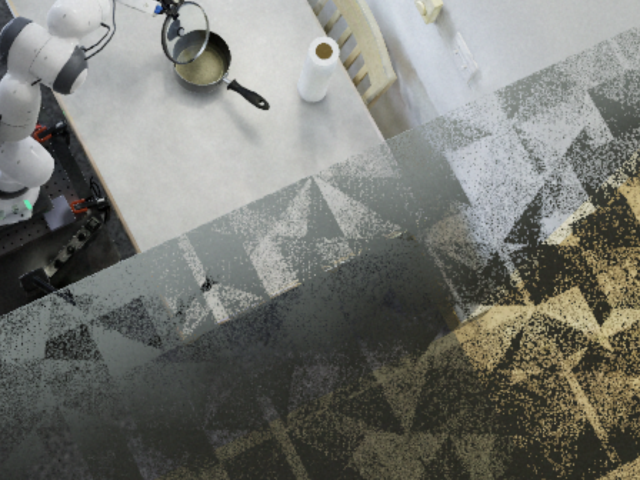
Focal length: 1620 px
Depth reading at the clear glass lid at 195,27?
The clear glass lid at 195,27 sits about 4.39 m away.
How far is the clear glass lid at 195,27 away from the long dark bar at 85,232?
~0.63 m
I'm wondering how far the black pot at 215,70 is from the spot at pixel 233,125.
Around 0.16 m, point to point.
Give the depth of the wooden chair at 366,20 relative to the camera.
About 4.45 m from the camera.
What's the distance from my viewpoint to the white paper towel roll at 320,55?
Somewhere near 4.34 m.
